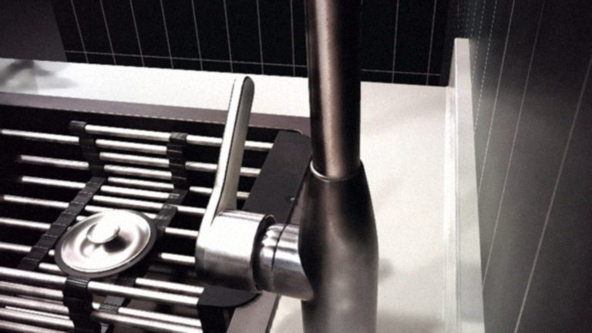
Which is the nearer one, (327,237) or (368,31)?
(327,237)

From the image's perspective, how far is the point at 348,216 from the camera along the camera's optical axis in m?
0.262

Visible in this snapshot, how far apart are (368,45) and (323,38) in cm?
112.0

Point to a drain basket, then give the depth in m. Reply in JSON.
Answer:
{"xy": [32, 307], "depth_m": 0.432}

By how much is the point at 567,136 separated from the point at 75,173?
0.574m

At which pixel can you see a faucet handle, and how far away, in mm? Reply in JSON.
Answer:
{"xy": [220, 263], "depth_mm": 298}

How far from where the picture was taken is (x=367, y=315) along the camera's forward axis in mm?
300

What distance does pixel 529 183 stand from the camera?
21.4cm

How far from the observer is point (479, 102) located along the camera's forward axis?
0.414 meters

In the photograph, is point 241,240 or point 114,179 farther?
point 114,179

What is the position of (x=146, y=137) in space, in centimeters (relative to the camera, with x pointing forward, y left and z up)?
(56.4, 14.4, 2.8)

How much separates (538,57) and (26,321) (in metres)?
0.404

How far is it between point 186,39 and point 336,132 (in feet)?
4.009

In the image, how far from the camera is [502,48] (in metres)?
0.322

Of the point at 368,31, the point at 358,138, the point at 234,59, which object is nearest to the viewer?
the point at 358,138

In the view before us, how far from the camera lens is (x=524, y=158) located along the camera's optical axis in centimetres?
22.9

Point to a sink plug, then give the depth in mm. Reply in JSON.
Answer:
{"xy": [102, 237], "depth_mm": 501}

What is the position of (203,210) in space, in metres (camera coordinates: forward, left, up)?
(0.563, 0.089, -0.043)

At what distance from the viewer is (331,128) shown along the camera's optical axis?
0.787 feet

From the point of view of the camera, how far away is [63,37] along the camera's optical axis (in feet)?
4.809
